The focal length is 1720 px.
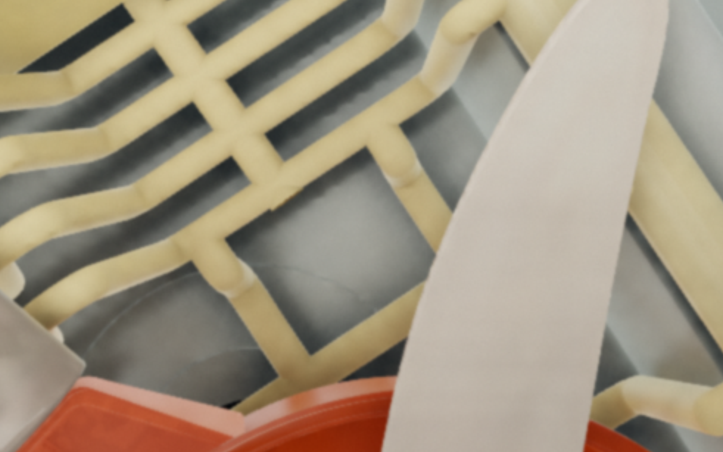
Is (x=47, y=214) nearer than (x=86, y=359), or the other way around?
(x=47, y=214)

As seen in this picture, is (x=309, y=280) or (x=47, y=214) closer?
(x=47, y=214)

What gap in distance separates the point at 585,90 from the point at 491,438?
0.04 m

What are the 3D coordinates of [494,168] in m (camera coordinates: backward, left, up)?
(-0.168, -0.013, 0.006)

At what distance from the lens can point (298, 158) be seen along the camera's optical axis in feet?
0.70

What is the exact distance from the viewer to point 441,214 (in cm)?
22.6

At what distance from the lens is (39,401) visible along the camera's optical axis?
0.18 meters

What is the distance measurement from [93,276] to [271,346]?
0.139ft

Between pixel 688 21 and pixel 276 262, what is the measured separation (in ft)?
0.25

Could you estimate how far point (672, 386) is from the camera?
19.4 centimetres

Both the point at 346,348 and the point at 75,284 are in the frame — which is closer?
the point at 75,284

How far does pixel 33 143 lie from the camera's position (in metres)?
0.19

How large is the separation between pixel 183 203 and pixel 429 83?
46 millimetres

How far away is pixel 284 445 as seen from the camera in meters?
0.21

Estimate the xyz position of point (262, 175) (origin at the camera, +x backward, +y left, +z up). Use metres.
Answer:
(-0.215, 0.012, 0.006)

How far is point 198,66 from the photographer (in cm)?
21.5

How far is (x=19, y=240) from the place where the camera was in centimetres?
18.7
